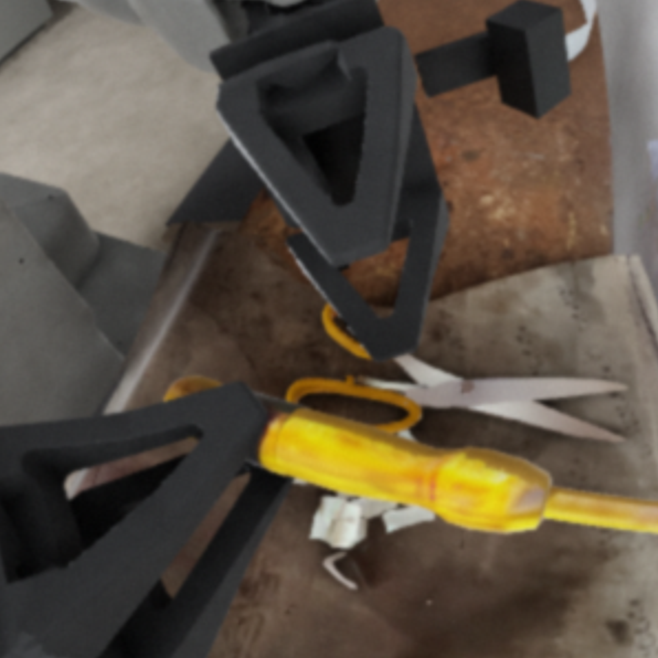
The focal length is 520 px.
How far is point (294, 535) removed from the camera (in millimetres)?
302

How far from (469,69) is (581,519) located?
183 mm

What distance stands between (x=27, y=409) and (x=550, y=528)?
44.6 cm

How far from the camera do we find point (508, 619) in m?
0.262

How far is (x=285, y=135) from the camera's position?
0.159m

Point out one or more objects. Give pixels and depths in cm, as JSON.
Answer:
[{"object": "yellow handled scissors", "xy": [495, 398], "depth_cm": 32.2}, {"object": "yellow screwdriver", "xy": [513, 495], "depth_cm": 9.3}]

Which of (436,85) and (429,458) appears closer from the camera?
(429,458)

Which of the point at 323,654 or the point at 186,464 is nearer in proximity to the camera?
the point at 186,464

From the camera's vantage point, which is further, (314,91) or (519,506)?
(314,91)

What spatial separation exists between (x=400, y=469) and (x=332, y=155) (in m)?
0.147

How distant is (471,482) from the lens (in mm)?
96

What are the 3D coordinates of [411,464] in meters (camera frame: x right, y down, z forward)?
(0.017, 0.028, 0.105)

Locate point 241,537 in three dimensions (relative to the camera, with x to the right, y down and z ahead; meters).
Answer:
(-0.021, 0.054, 0.125)

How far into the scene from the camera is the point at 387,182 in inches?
5.03

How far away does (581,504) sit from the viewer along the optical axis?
0.294 feet

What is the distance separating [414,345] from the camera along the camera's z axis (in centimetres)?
16.0

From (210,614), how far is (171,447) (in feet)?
0.727

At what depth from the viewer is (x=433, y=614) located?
0.885ft
